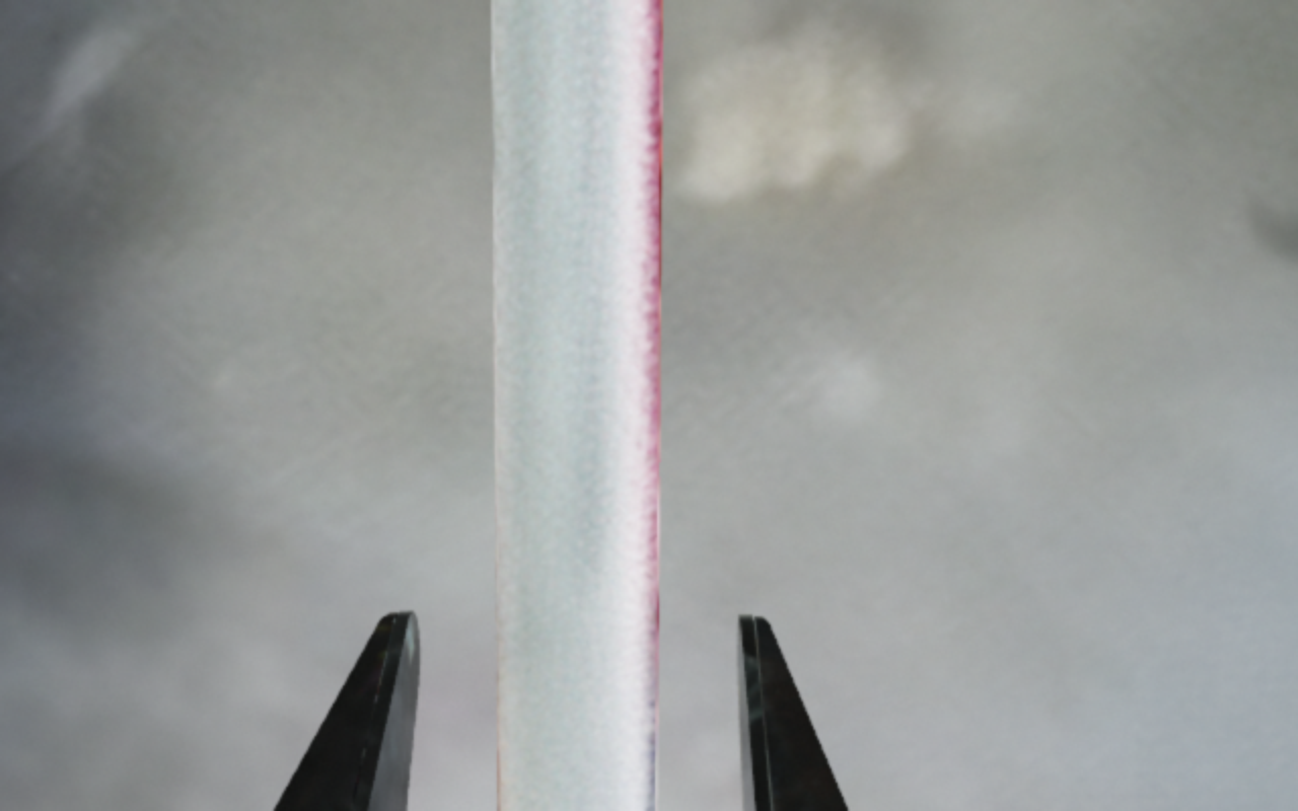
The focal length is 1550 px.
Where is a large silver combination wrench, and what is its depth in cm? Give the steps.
Location: (550, 487)
Edge pixels: (494, 405), (660, 405)
Size in pixels = 660 - 494 = 166 px
Real size ≈ 1.4 cm
Distance = focal length · real size / size in pixels = 1550 · 1.4 / 166 = 13.1 cm
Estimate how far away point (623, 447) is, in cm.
13.0
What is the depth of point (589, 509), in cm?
13.1
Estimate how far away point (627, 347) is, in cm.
12.9
